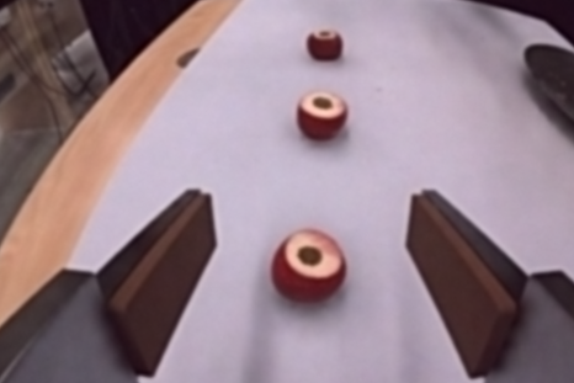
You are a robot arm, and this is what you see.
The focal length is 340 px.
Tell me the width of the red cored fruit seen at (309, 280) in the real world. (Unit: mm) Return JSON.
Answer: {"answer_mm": 28}
